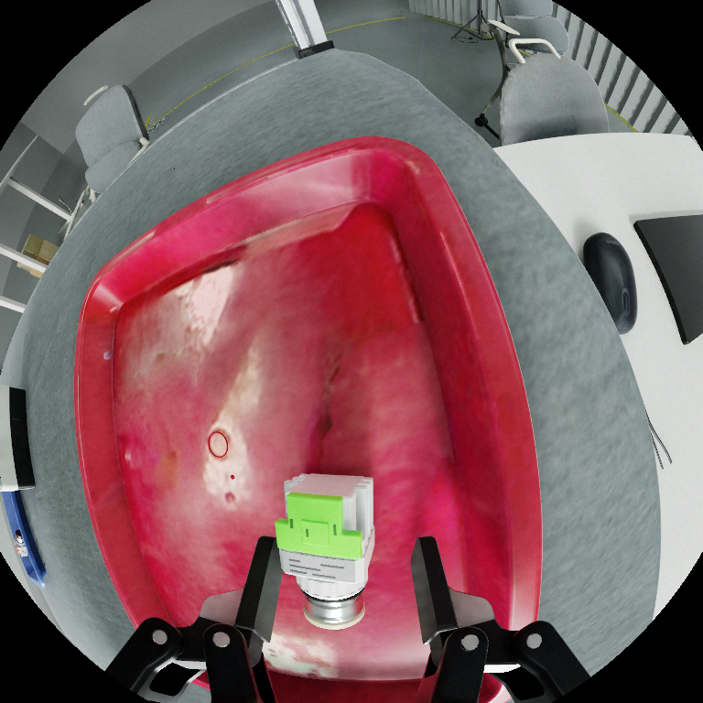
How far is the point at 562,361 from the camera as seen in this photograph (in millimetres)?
99

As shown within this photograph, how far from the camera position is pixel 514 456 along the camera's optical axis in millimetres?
72

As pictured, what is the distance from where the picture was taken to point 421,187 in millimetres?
96

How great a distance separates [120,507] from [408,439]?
0.20 meters

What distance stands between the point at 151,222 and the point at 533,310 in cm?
27.7

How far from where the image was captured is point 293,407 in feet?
0.38

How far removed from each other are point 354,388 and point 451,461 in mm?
49

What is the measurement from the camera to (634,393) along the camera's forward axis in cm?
8.6

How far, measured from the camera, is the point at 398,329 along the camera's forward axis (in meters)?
0.11

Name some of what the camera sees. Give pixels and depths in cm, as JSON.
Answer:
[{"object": "white switch", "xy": [327, 532], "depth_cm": 7.3}]

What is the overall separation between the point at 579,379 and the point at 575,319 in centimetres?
2.8

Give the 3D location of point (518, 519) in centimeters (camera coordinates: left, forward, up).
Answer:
(-5.4, 6.7, -5.4)

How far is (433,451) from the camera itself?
0.331 feet

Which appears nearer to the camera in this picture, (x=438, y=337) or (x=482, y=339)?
(x=482, y=339)

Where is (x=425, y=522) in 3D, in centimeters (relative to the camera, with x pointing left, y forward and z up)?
(-3.0, 9.6, -6.9)

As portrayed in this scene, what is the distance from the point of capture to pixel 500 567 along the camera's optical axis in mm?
68

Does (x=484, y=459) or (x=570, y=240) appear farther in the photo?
(x=570, y=240)

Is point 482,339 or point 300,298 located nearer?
point 482,339
